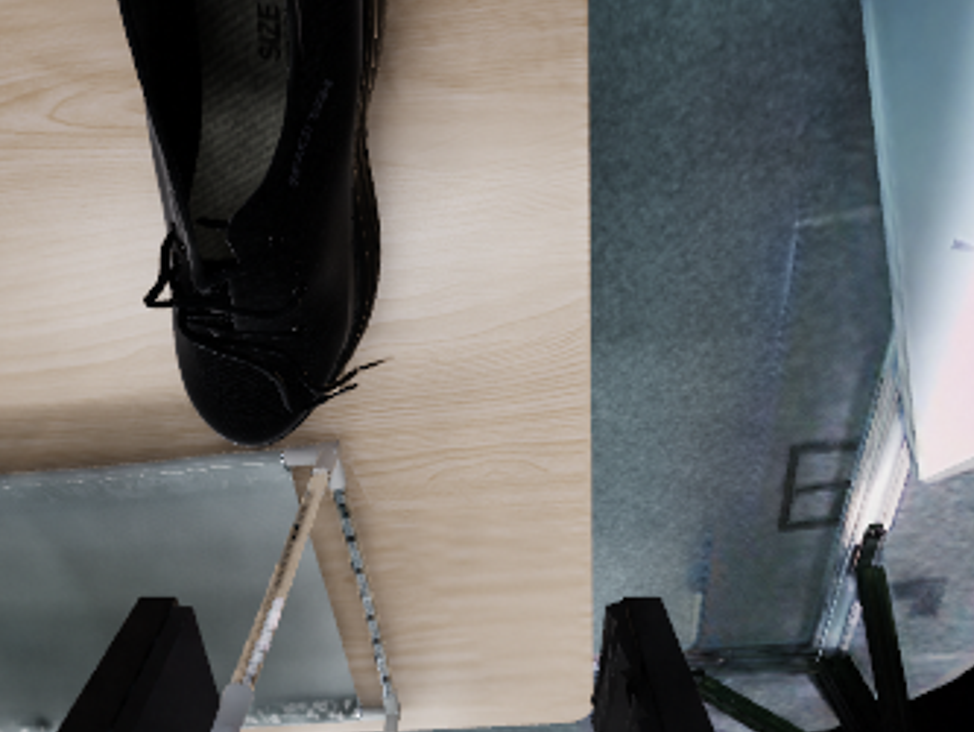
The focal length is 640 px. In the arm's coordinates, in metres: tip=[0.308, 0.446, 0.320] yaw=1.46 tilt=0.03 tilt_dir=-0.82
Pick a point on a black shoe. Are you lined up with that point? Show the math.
Black shoe: at (270, 115)
Spot straight below the gripper: (449, 244)
Offset right in the image ≈ -0.078 m
Offset up in the image ≈ 0.064 m
Image right, in the arm's axes = (cos(yaw), sin(yaw)) = (cos(1.46), sin(1.46)) = (0.111, 0.994)
Image up, in the arm's axes = (-sin(yaw), cos(yaw)) = (-0.994, 0.111)
Move = offset right * image right + offset up * image up = -0.078 * (0.111, 0.994) + 0.064 * (-0.994, 0.111) = (-0.072, -0.070) m
Target = tip + move = (0.308, 0.446) + (-0.072, -0.070) = (0.236, 0.376) m
Distance to move = sqrt((-0.072)^2 + (-0.070)^2) = 0.100 m
Lined up (within 0.02 m)? 0.100 >= 0.02, so no
